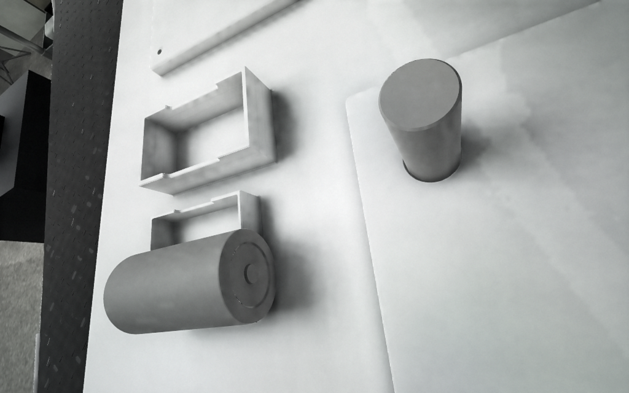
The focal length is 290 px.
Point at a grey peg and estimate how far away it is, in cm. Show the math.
Location: (417, 132)
Edges: (384, 120), (461, 120)
Apparent size = 461 - 384 = 77 px
True size ≈ 1.7 cm
Depth = focal length · true size / apparent size = 290 · 1.7 / 77 = 6.4 cm
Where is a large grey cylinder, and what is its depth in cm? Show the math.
Location: (162, 302)
Edges: (105, 309), (275, 269)
Apparent size = √((275 - 105)² + (309 - 269)²) = 175 px
True size ≈ 6.5 cm
Depth = focal length · true size / apparent size = 290 · 6.5 / 175 = 10.8 cm
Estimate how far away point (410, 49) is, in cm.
11.7
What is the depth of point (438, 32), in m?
0.11
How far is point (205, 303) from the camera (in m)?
0.09
